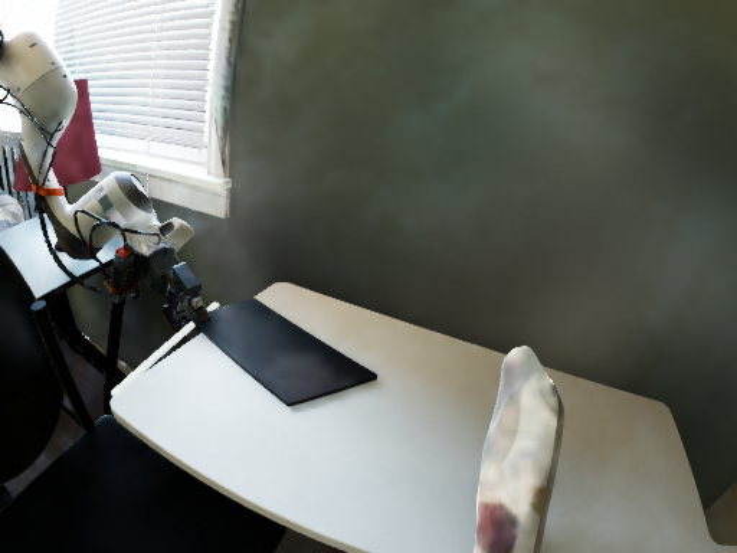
| closer: the elongated faceted slab near 510,529 or the black rectangular panel near 269,363 | The elongated faceted slab. |
| depth offset the point at 205,284 relative to the point at 649,179 | 382 millimeters. |
| sensor-to-point at 654,23 distance | 359 millimeters. |
| camera range to the point at 462,248 | 608 millimeters. |
